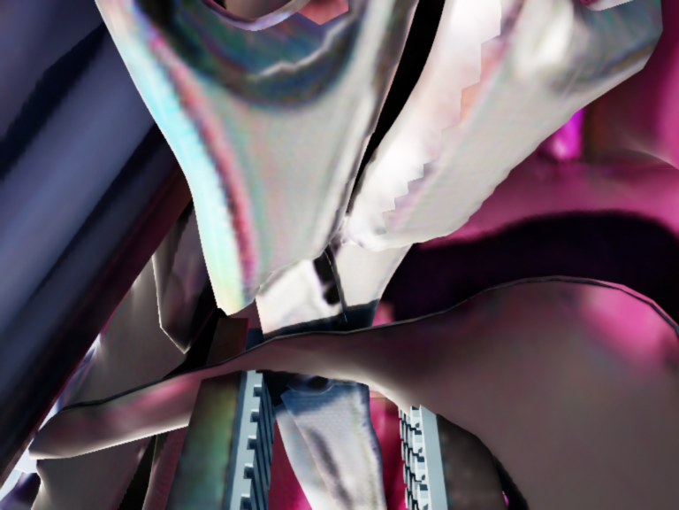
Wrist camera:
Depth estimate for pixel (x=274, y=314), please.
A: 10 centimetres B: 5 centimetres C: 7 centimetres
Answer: A
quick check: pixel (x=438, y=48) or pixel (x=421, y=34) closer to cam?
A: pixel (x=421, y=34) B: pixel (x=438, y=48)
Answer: B
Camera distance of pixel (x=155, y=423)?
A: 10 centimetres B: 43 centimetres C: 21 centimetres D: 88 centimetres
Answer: A
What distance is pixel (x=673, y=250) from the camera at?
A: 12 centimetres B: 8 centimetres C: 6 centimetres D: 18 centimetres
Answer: B
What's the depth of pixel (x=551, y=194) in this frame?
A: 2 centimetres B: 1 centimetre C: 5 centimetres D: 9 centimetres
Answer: D
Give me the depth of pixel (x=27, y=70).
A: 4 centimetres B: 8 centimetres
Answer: B
